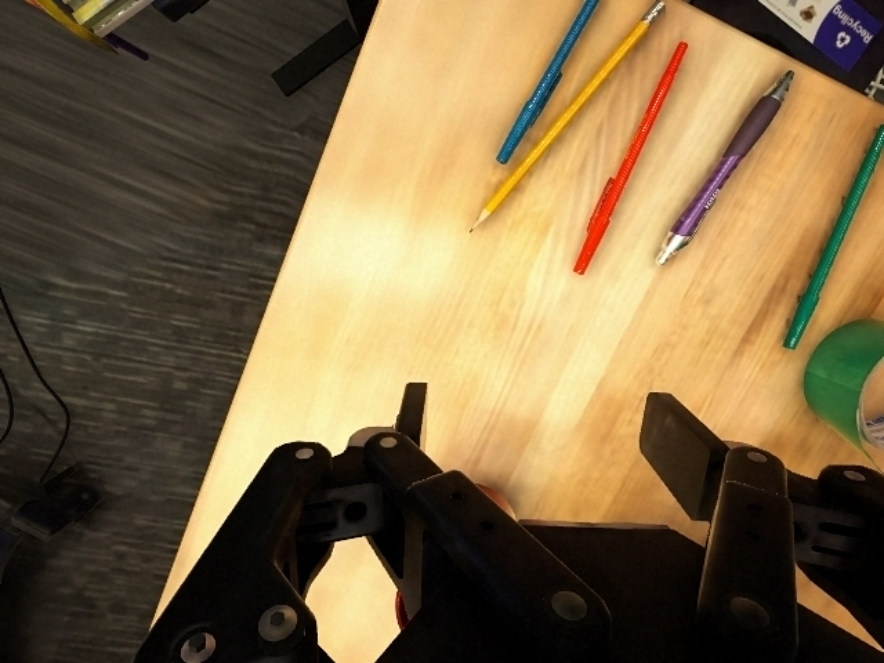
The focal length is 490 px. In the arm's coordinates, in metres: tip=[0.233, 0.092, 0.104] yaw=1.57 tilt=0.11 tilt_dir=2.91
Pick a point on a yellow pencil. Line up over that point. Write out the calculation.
Yellow pencil: at (506, 188)
Where the gripper would land: (482, 313)
Offset right in the image ≈ 0.010 m
Offset up in the image ≈ 0.083 m
Image right, in the arm's axes = (cos(yaw), sin(yaw)) = (cos(1.57), sin(1.57)) = (0.001, 1.000)
Image up, in the arm's axes = (-sin(yaw), cos(yaw)) = (-1.000, 0.001)
Move = offset right · image right + offset up · image up = 0.010 · (0.001, 1.000) + 0.083 · (-1.000, 0.001) = (-0.083, 0.010) m
Target = tip + move = (0.233, 0.092) + (-0.083, 0.010) = (0.150, 0.102) m
Distance to move = √((-0.083)² + 0.010²) = 0.084 m
Already lined up (within 0.02 m)? 0.084 ≥ 0.02, so no
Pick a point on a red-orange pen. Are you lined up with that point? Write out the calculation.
Red-orange pen: at (667, 80)
Where the gripper would land: (482, 313)
Offset right in the image ≈ 0.106 m
Offset up in the image ≈ 0.151 m
Image right, in the arm's axes = (cos(yaw), sin(yaw)) = (cos(1.57), sin(1.57)) = (0.001, 1.000)
Image up, in the arm's axes = (-sin(yaw), cos(yaw)) = (-1.000, 0.001)
Move = offset right · image right + offset up · image up = 0.106 · (0.001, 1.000) + 0.151 · (-1.000, 0.001) = (-0.151, 0.106) m
Target = tip + move = (0.233, 0.092) + (-0.151, 0.106) = (0.082, 0.198) m
Distance to move = √((-0.151)² + 0.106²) = 0.184 m
Lined up (within 0.02 m)? 0.184 ≥ 0.02, so no
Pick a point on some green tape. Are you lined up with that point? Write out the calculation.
Green tape: at (839, 372)
Where the gripper would land: (482, 313)
Offset right in the image ≈ 0.235 m
Offset up in the image ≈ -0.027 m
Image right, in the arm's axes = (cos(yaw), sin(yaw)) = (cos(1.57), sin(1.57)) = (0.001, 1.000)
Image up, in the arm's axes = (-sin(yaw), cos(yaw)) = (-1.000, 0.001)
Move = offset right · image right + offset up · image up = 0.235 · (0.001, 1.000) + (-0.027) · (-1.000, 0.001) = (0.027, 0.235) m
Target = tip + move = (0.233, 0.092) + (0.027, 0.235) = (0.260, 0.327) m
Distance to move = √(0.027² + 0.235²) = 0.237 m
Lined up (within 0.02 m)? 0.237 ≥ 0.02, so no
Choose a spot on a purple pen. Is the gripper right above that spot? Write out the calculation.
Purple pen: at (695, 209)
Where the gripper would land: (482, 313)
Offset right in the image ≈ 0.132 m
Offset up in the image ≈ 0.074 m
Image right, in the arm's axes = (cos(yaw), sin(yaw)) = (cos(1.57), sin(1.57)) = (0.001, 1.000)
Image up, in the arm's axes = (-sin(yaw), cos(yaw)) = (-1.000, 0.001)
Move = offset right · image right + offset up · image up = 0.132 · (0.001, 1.000) + 0.074 · (-1.000, 0.001) = (-0.074, 0.132) m
Target = tip + move = (0.233, 0.092) + (-0.074, 0.132) = (0.159, 0.224) m
Distance to move = √((-0.074)² + 0.132²) = 0.151 m
Lined up (within 0.02 m)? 0.151 ≥ 0.02, so no
